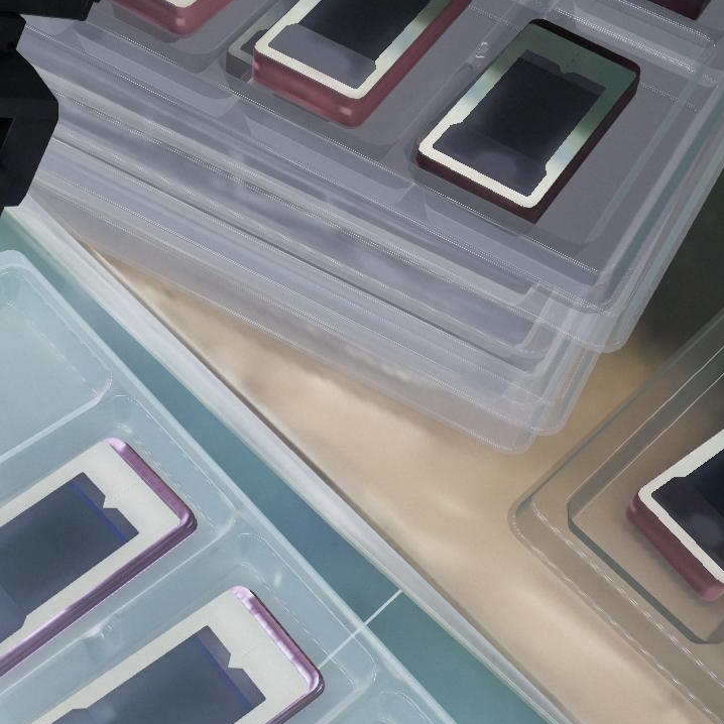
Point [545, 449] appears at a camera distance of 53.5 centimetres.
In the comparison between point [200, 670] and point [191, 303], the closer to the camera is point [200, 670].
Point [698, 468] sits 50.9 centimetres from the camera.
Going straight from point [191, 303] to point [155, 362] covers 3.3 centimetres.
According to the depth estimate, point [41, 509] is 47.5 centimetres from the camera.
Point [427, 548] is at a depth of 49.8 centimetres.
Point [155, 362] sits 54.6 centimetres from the camera.
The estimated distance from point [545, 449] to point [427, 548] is 7.7 centimetres.
